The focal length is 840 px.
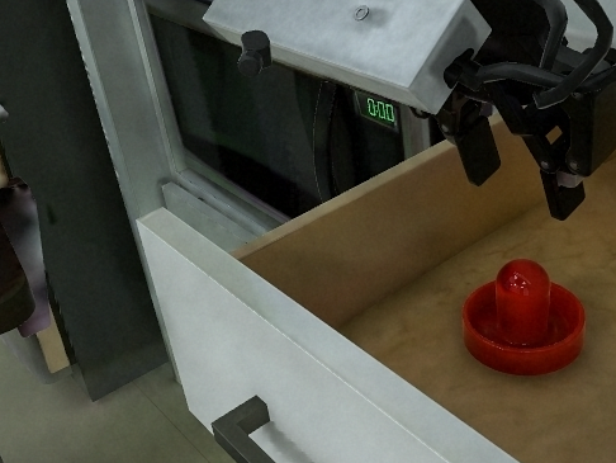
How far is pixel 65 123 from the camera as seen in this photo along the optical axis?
1291 mm

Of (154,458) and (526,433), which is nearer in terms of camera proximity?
(526,433)

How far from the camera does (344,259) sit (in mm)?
555

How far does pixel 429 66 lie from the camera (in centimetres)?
28.1

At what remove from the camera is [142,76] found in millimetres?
1224

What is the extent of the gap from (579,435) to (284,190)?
25.09 inches

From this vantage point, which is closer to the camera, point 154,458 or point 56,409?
point 154,458

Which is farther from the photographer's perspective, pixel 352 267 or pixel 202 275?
pixel 352 267

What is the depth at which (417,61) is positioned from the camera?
28.0cm

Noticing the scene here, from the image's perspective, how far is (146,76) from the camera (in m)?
1.227

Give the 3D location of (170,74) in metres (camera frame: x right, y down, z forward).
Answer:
(-0.193, -0.220, 1.175)

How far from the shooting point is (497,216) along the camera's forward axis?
64.2 centimetres

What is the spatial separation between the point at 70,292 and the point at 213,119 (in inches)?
18.35

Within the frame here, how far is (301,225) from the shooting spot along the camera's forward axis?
0.521 m

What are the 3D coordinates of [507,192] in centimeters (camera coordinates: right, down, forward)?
(15.0, -3.0, 63.9)

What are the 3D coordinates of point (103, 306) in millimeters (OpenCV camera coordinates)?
(-357, 130, 1464)

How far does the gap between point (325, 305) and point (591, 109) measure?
0.814 feet

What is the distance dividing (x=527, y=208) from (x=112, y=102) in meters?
0.730

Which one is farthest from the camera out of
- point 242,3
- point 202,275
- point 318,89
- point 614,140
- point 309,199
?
point 309,199

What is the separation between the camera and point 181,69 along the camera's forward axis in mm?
1137

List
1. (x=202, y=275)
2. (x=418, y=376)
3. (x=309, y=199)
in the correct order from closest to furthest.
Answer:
(x=202, y=275) → (x=418, y=376) → (x=309, y=199)

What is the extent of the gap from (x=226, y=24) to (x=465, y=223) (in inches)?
12.36

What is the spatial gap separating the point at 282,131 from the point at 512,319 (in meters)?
0.530
